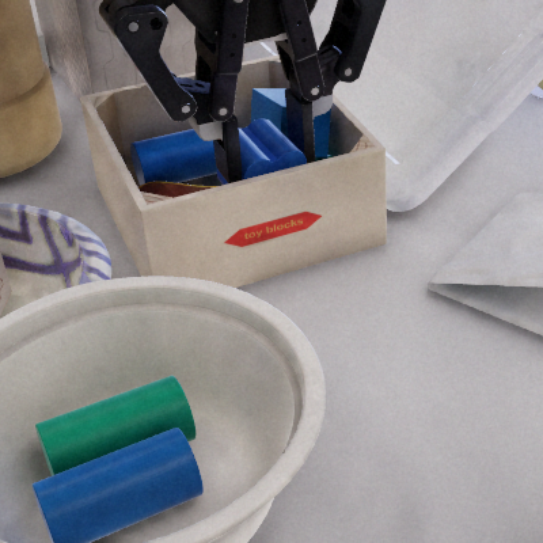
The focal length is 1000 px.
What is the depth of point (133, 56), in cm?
44.2
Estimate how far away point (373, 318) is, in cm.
51.1
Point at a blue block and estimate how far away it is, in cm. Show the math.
Pixel: (94, 516)
Edge pixels: (43, 520), (195, 460)
Apparent size = √((195 - 43)² + (520 - 460)²) = 163 px
True size ≈ 5.9 cm
Distance = focal length · true size / apparent size = 1000 · 5.9 / 163 = 36.2 cm
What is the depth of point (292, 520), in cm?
41.0
